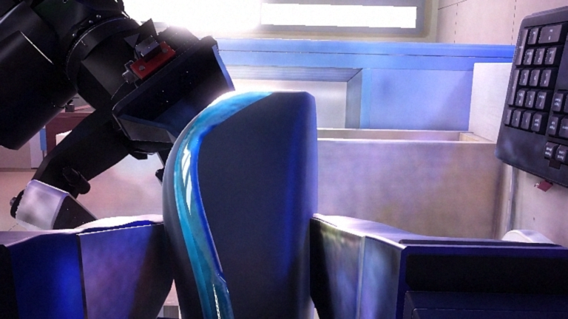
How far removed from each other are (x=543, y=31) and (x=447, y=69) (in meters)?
0.235

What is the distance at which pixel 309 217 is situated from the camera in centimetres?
13.5

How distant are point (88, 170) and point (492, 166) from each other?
454mm

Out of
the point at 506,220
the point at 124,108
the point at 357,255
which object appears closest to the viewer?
the point at 357,255

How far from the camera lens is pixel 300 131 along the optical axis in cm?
13.6

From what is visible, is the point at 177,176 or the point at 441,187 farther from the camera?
the point at 441,187

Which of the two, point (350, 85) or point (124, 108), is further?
point (350, 85)

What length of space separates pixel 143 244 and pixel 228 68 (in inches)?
24.30

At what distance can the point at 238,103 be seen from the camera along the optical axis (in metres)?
0.142

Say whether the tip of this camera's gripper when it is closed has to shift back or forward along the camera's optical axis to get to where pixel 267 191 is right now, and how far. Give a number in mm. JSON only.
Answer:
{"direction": "back", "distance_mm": 32}

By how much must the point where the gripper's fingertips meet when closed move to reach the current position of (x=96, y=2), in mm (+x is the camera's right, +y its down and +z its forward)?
(-107, -120, 183)

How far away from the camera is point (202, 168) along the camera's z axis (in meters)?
0.125

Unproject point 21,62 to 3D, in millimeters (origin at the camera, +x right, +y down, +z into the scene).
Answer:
(-157, -58, 317)

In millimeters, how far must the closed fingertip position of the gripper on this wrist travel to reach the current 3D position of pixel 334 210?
469

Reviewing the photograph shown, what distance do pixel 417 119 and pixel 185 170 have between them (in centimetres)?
63.7

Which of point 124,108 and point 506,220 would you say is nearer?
point 124,108

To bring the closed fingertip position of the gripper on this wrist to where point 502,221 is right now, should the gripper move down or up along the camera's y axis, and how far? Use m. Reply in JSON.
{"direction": "down", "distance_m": 0.050}

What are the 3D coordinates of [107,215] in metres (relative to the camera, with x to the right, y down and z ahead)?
(-0.204, 0.064, 0.614)

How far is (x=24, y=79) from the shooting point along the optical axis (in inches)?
12.57

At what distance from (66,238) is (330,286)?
0.055 metres

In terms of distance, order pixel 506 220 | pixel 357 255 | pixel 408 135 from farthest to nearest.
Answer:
pixel 408 135
pixel 506 220
pixel 357 255

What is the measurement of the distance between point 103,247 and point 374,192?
529 mm

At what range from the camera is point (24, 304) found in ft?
0.250

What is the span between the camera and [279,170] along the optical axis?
12.4 centimetres

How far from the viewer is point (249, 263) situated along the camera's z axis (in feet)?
0.354

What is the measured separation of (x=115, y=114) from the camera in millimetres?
240

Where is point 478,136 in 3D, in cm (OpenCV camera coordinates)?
(24.3, -2.9, 66.3)
